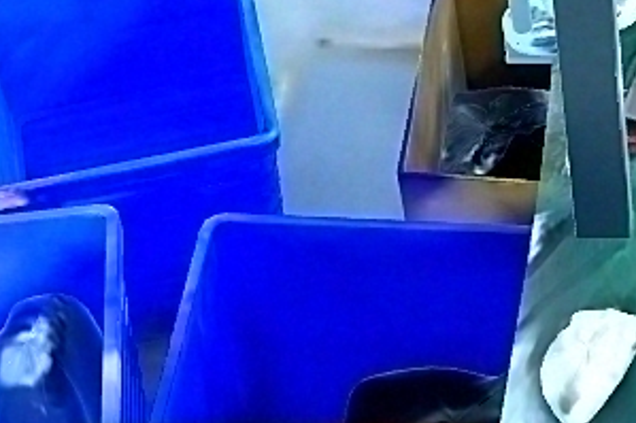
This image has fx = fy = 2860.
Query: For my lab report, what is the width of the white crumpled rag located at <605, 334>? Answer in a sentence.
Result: I'd say 8 centimeters.
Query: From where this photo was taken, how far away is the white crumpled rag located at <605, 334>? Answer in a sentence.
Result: The white crumpled rag located at <605, 334> sits about 291 centimeters away.
